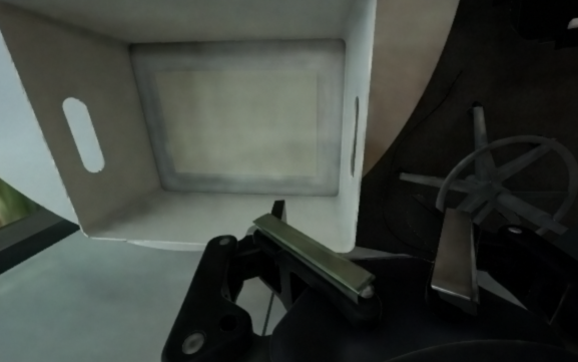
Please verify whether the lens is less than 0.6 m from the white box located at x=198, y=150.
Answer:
yes
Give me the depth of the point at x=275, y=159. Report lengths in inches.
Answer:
approx. 15.9 in
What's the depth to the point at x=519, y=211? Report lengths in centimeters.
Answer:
approx. 73.2 cm
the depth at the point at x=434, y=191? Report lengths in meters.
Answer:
approx. 1.134 m
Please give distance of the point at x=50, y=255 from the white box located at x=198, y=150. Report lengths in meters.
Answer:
approx. 1.058 m
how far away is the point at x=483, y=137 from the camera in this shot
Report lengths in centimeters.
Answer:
approx. 89.3 cm
